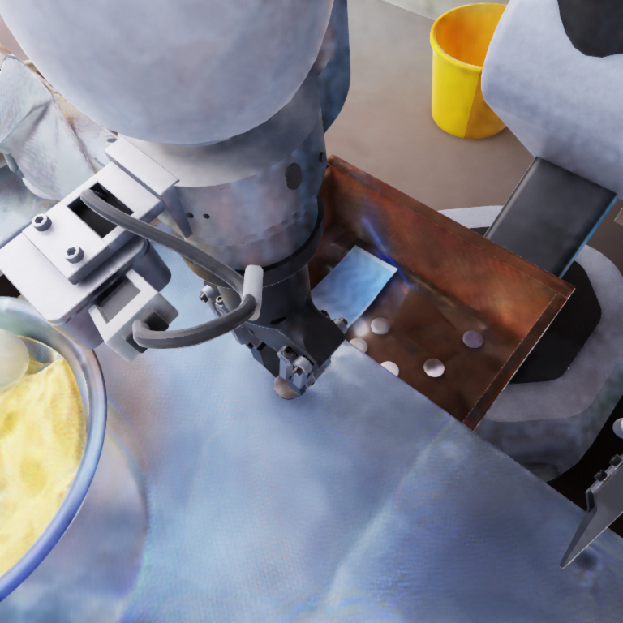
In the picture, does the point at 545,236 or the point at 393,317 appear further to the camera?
the point at 545,236

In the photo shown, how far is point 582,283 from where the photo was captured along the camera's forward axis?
0.928 meters

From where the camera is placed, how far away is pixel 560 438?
82.7cm

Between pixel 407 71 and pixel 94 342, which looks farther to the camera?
pixel 407 71

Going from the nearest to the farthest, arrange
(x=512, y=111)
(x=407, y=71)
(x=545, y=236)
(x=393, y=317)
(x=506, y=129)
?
(x=512, y=111), (x=393, y=317), (x=545, y=236), (x=506, y=129), (x=407, y=71)

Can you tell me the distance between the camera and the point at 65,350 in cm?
38.1

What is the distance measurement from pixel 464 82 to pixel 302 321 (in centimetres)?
135.2

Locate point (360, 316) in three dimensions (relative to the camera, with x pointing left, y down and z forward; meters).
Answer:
(-0.064, 0.007, 0.655)

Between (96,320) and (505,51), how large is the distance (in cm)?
44.4

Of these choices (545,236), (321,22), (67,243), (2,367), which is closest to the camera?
(321,22)

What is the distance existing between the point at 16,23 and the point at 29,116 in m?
0.328

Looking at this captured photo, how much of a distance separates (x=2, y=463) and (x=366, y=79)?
1704mm

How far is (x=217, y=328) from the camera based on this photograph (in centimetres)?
12.6

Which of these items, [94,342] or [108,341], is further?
[94,342]

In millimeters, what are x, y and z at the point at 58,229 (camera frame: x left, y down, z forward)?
(85, -27, 169)

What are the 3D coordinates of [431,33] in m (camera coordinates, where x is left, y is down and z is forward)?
(-0.338, -0.779, 1.420)

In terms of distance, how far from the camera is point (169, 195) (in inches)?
6.57

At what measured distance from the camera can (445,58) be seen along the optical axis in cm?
136.4

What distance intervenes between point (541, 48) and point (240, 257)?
37.5 cm

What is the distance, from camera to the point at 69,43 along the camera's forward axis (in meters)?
0.117

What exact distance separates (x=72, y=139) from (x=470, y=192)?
1.231 meters

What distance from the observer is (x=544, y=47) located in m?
0.428

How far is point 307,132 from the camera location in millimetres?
173
